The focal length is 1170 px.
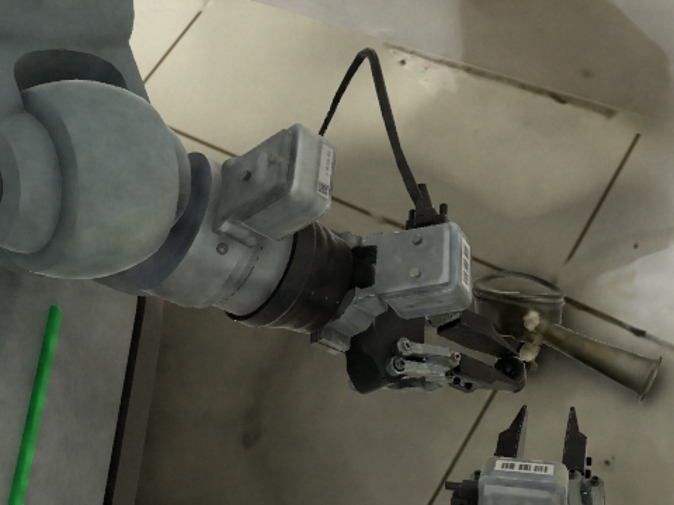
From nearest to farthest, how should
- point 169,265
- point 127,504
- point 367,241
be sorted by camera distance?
point 169,265 < point 367,241 < point 127,504

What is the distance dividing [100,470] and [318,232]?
0.232 metres

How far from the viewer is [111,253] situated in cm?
53.8

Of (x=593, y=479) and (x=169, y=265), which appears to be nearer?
(x=169, y=265)

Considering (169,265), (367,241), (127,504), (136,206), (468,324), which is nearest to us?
(136,206)

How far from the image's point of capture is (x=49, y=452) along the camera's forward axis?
25.74 inches

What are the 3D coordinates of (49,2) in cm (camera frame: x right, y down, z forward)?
(-13.5, -11.8, 55.5)

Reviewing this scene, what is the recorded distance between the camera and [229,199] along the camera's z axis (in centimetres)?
55.7

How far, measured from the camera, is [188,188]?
57.6 cm

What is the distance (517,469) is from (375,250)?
0.143 m

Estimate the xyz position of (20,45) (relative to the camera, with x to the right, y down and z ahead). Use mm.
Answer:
(-147, -96, 549)

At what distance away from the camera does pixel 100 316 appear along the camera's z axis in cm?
73.3

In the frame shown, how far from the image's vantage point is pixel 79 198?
51.6cm

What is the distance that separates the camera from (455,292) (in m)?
0.592

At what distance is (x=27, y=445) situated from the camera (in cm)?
62.5

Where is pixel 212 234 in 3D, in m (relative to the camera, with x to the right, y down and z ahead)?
(-0.059, -0.008, 0.561)

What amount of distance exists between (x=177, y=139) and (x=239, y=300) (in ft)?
0.285

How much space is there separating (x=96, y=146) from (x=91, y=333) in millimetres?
225

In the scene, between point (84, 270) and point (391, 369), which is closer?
point (84, 270)

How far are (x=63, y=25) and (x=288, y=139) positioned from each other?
124mm

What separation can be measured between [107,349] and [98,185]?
0.246m

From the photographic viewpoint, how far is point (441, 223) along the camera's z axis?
613 millimetres
